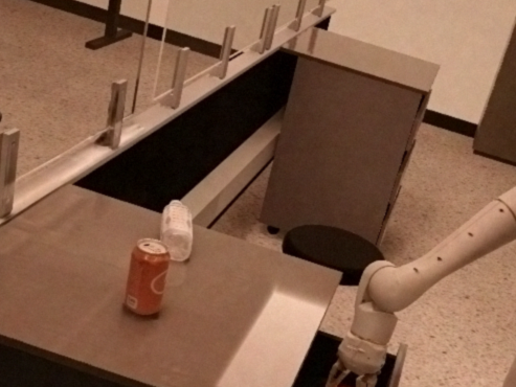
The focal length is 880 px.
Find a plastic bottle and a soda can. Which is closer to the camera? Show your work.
Plastic bottle: pixel (180, 222), depth ≈ 176.4 cm
Soda can: pixel (146, 292), depth ≈ 150.8 cm
Compare the depths: 150.8 < 176.4
Closer to the camera: soda can
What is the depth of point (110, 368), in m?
1.376
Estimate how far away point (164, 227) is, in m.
1.745
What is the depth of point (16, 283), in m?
1.522
